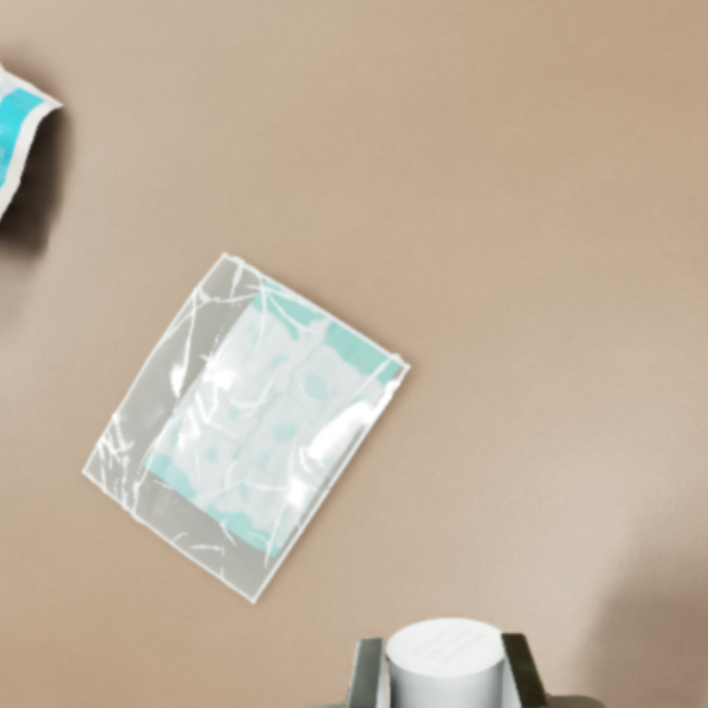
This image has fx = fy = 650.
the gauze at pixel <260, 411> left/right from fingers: Left: 65 millimeters
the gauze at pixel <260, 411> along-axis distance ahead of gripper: 85 millimeters
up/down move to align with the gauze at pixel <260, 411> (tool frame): Up: 55 millimeters
